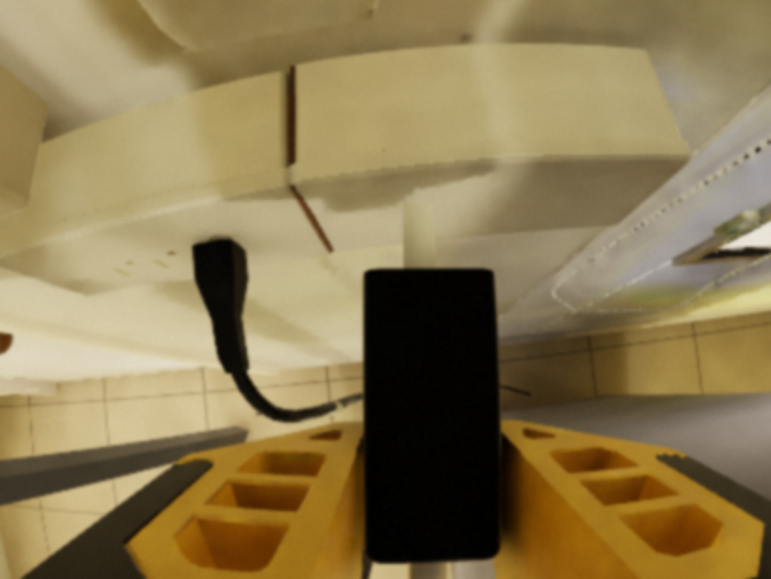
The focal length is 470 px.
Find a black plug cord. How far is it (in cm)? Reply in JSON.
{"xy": [210, 263], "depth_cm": 14.9}
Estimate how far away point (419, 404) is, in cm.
7.2
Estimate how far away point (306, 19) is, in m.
0.08
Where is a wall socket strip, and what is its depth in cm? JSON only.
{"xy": [583, 131], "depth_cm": 12.1}
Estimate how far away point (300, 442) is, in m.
0.07
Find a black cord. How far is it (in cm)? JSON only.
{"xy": [306, 413], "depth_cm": 21.4}
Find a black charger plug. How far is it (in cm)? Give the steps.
Position in the image: (438, 323)
Endpoints: (363, 415), (501, 415)
Span in the image = 501 - 363 = 138 px
Physical span ≈ 2.2 cm
Distance = focal length · physical span / span in the image = 470 · 2.2 / 138 = 7.5 cm
